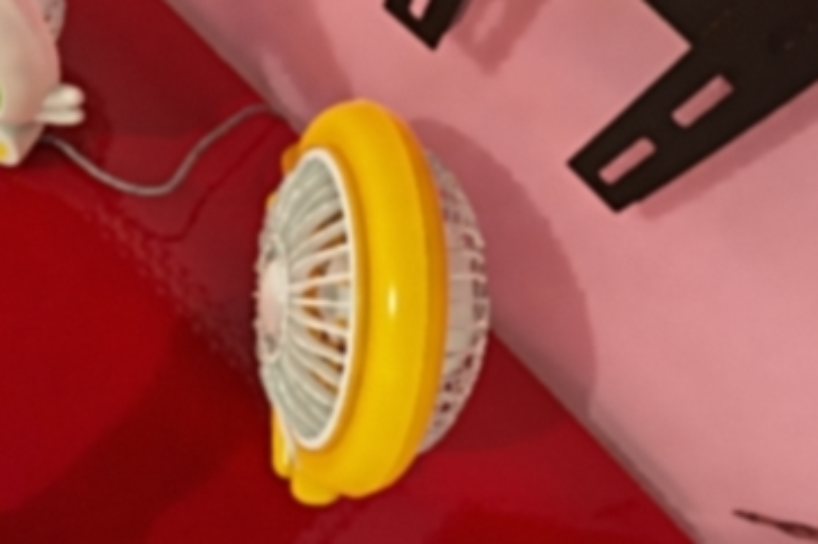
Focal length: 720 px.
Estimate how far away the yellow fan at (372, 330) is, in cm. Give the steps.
Physical size ≈ 20.9 cm
Endpoints: (356, 101), (384, 486)
Apparent size = √((384 - 356)² + (486 - 101)²) = 386 px
Distance from the camera = focal length · physical size / apparent size = 720 · 20.9 / 386 = 39.0 cm
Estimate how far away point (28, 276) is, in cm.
56.6
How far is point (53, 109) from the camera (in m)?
0.524
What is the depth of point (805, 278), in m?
0.295
